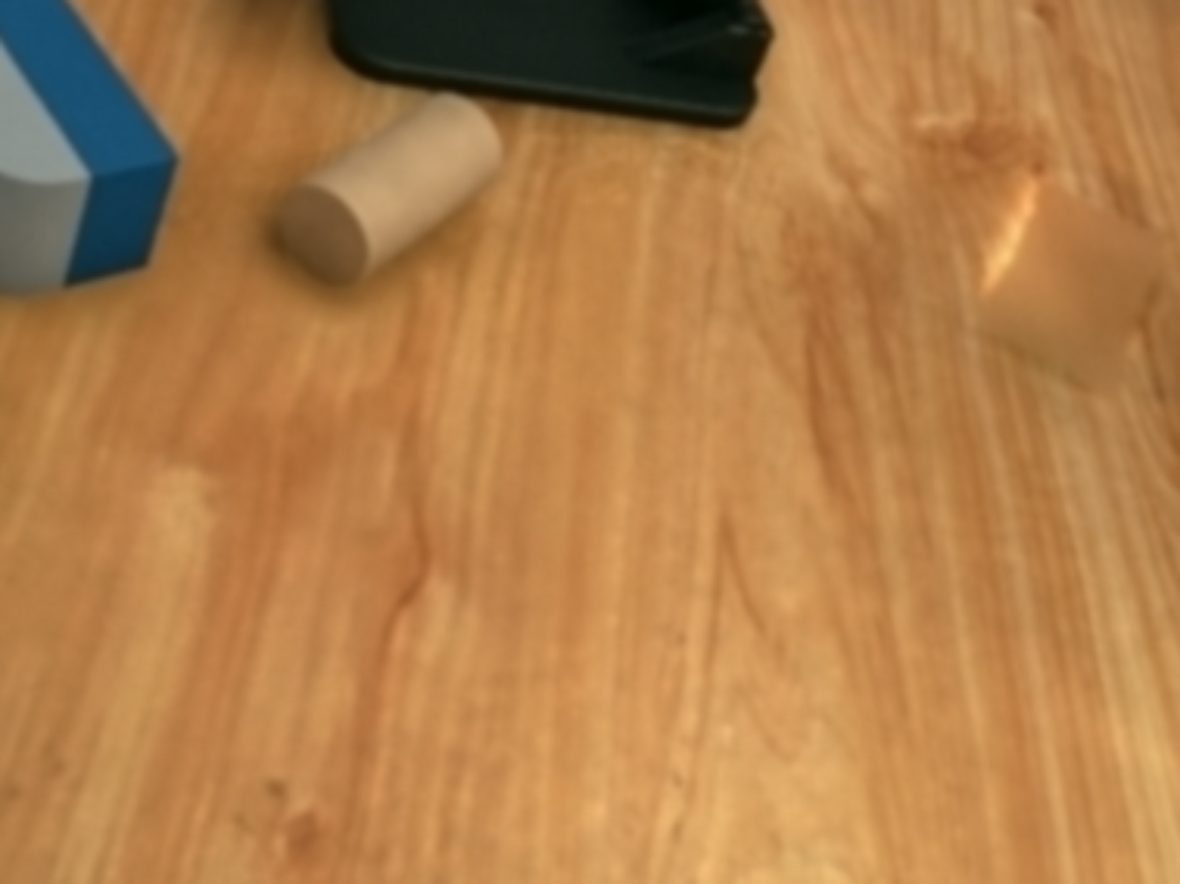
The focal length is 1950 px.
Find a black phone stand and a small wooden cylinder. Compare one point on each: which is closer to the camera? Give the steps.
Black phone stand: pixel (396, 7), depth ≈ 47.6 cm
Small wooden cylinder: pixel (396, 197), depth ≈ 40.3 cm
Comparison: 40.3 < 47.6
Closer: small wooden cylinder
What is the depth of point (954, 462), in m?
0.433
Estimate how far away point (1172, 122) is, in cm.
57.0
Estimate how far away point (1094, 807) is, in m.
0.375
